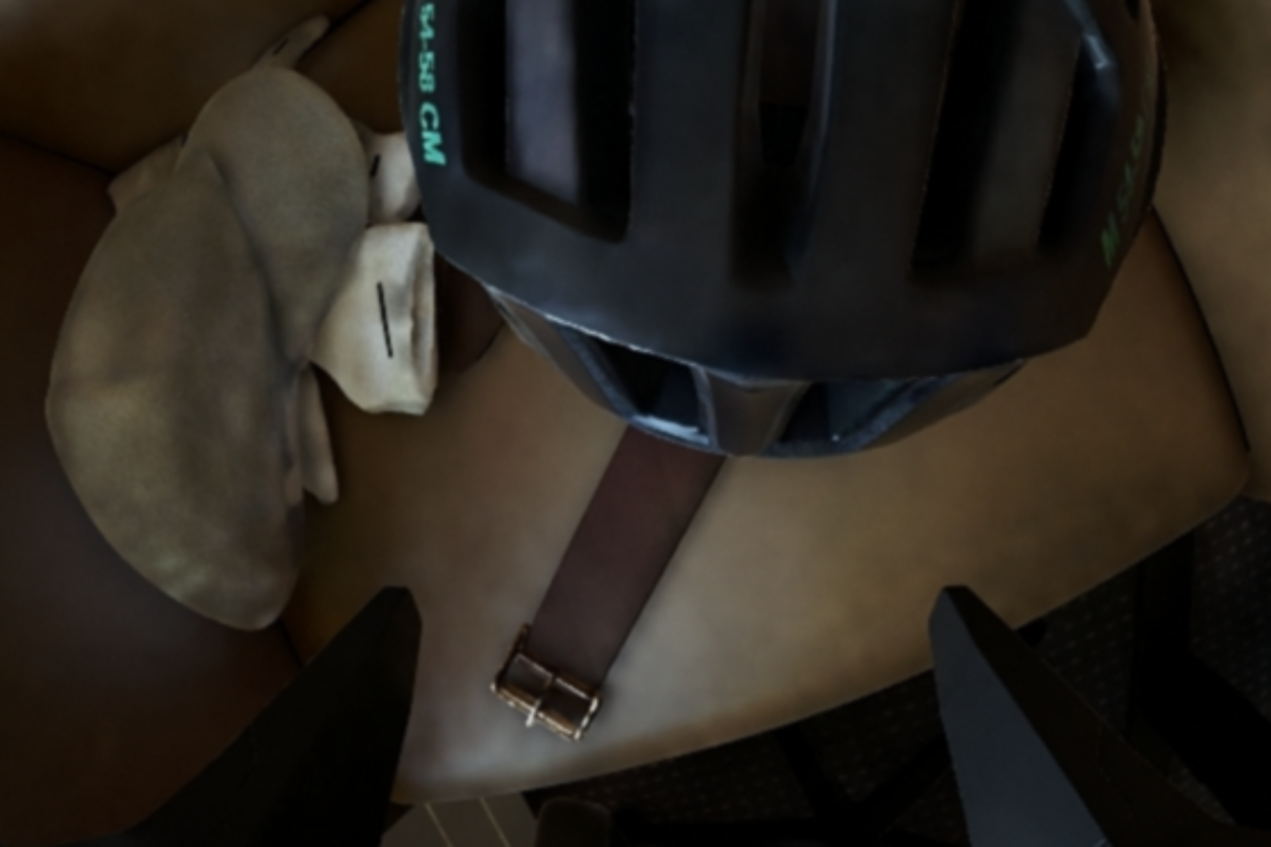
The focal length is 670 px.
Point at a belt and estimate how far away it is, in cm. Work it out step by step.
Location: (611, 530)
Edge pixels: (563, 557), (648, 601)
Size in pixels = sqrt((648 - 563)^2 + (601 - 557)^2) = 96 px
Physical size ≈ 4.1 cm
Distance = focal length * physical size / size in pixels = 670 * 4.1 / 96 = 28.6 cm
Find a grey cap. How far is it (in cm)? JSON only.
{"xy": [194, 471], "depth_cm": 23.4}
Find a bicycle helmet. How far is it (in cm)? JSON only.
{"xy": [977, 257], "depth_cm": 11.3}
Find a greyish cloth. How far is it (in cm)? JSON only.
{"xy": [316, 441], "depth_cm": 31.0}
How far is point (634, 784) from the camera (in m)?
0.805
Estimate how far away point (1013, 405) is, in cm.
24.6
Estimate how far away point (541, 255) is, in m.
0.121
